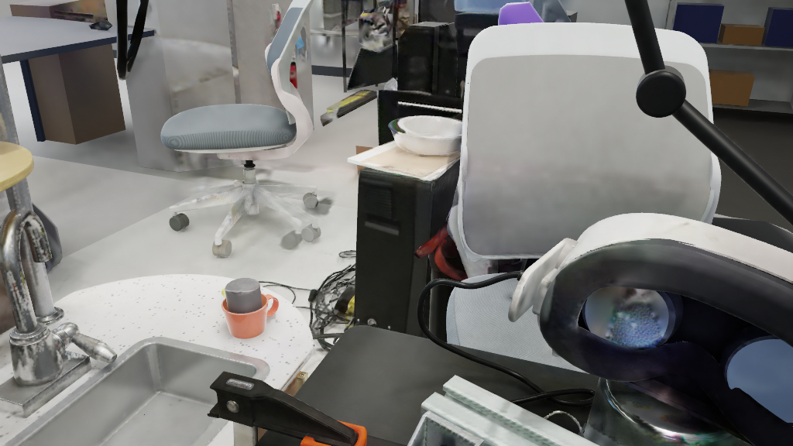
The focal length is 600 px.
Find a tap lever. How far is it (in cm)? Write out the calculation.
Position in the image: (85, 341)
Opposite edges: (57, 328), (112, 363)
Size in the image = √((112 − 57)² + (363 − 328)²) = 65 px
Physical size ≈ 7.2 cm
Depth = focal length × physical size ÷ size in the image = 600 × 7.2 ÷ 65 = 66.5 cm
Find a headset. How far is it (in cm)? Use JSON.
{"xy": [701, 290], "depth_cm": 30.9}
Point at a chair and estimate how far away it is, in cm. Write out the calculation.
Position in the image: (190, 128)
Opposite edges: (161, 131), (312, 126)
Size in the image = √((312 − 161)² + (131 − 126)²) = 151 px
Physical size ≈ 54.6 cm
Depth = focal length × physical size ÷ size in the image = 600 × 54.6 ÷ 151 = 217.0 cm
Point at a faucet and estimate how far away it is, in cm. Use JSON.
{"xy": [12, 248], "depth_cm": 60.6}
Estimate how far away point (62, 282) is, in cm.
203.4
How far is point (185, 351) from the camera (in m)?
0.74
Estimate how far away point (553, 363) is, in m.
0.90
